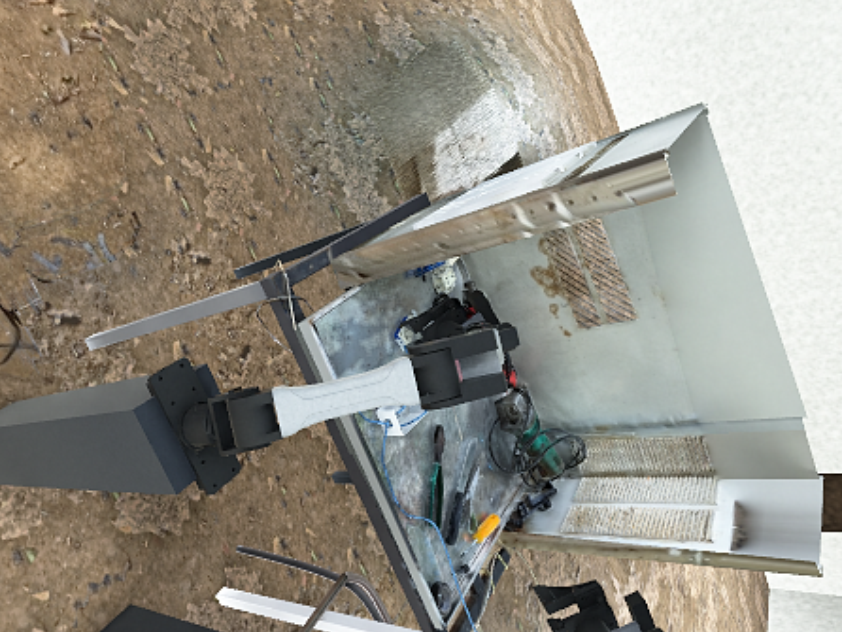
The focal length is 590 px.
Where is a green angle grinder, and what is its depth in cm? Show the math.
Location: (533, 444)
Endpoints: (496, 411), (562, 474)
Apparent span = √((562 − 496)² + (474 − 411)²) = 91 px
Actual span ≈ 24.1 cm
Depth = focal length × actual span ÷ apparent span = 590 × 24.1 ÷ 91 = 156.3 cm
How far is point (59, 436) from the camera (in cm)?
101.1
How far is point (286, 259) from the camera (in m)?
1.861
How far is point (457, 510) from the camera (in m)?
1.309
